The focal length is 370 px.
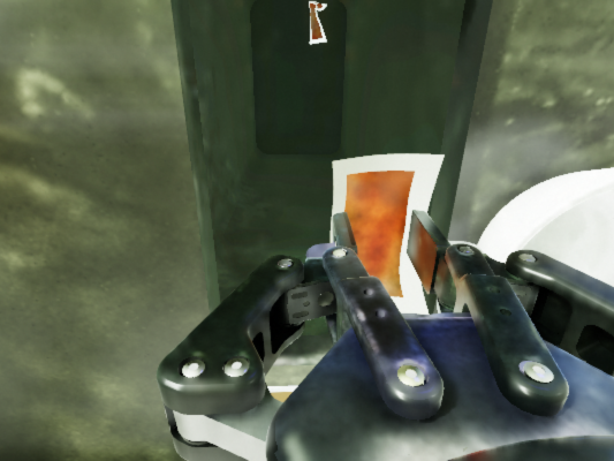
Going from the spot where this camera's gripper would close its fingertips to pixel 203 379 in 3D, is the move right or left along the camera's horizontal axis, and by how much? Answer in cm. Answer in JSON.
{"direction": "left", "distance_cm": 5.5}

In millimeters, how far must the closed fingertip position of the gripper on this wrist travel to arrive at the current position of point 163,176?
109

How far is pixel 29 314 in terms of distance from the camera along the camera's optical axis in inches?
8.46

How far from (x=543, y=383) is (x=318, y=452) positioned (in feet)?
0.15

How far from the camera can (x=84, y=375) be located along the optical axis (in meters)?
0.24

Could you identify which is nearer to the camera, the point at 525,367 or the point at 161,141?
the point at 525,367

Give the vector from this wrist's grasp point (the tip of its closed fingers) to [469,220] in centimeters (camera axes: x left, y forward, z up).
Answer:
(-5.6, 2.7, 0.5)

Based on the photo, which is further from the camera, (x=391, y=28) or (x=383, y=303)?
(x=391, y=28)

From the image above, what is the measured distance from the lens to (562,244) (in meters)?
0.20

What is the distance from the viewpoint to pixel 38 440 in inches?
10.23

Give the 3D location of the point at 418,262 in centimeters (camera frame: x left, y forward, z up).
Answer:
(-4.8, 15.6, -1.4)

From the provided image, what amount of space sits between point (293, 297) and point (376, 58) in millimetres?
540

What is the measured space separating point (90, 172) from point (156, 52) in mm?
67

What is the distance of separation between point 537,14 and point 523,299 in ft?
0.41

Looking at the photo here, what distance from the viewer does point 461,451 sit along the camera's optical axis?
0.07 meters

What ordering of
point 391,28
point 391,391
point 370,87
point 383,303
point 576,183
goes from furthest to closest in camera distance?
point 370,87 > point 391,28 > point 576,183 > point 383,303 > point 391,391

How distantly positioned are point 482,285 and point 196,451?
3.30 inches

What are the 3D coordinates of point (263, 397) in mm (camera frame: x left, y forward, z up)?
(10, 84, -38)

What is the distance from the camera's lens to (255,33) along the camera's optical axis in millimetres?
813

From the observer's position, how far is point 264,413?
0.08m

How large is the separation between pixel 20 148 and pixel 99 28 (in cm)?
7.0

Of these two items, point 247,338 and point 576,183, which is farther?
point 576,183

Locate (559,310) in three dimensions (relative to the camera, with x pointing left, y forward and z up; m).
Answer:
(-0.082, 0.119, -0.026)

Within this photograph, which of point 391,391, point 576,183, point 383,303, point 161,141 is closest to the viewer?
point 391,391

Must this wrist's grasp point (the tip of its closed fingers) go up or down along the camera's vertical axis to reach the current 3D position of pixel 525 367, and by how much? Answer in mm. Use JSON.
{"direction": "down", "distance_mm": 28}

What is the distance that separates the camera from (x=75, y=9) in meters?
0.15

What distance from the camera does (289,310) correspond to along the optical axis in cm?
12.1
